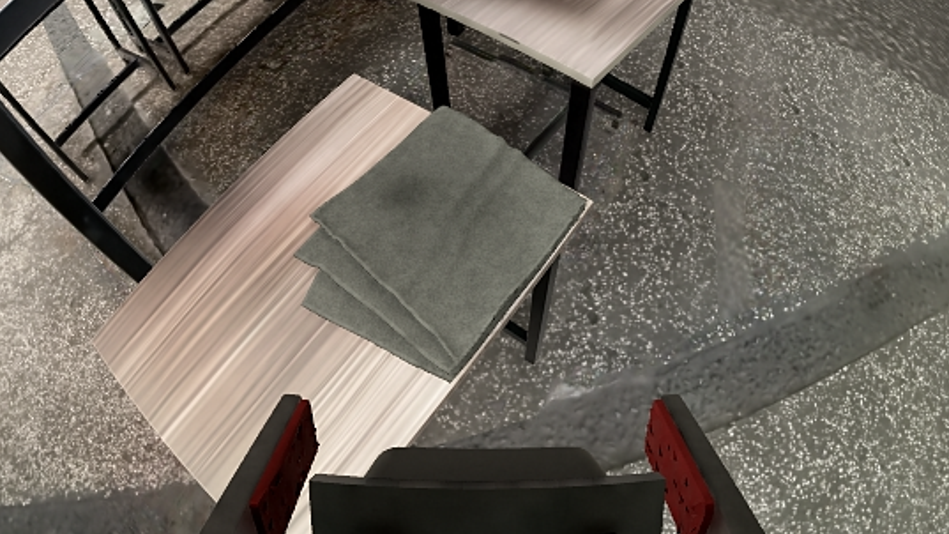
**Question:** please estimate depth for the grey cloth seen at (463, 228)
A. 0.21 metres
B. 0.45 metres
C. 0.31 metres
**Answer:** B

**Question:** You're trying to reach the grey cloth. Move left or right?
A. left
B. right
**Answer:** A

**Question:** How deep is the light wooden stool seen at (197, 306) relative to the fingertips, in the gripper's pointing direction?
A. 0.29 metres
B. 0.55 metres
C. 0.15 metres
**Answer:** A

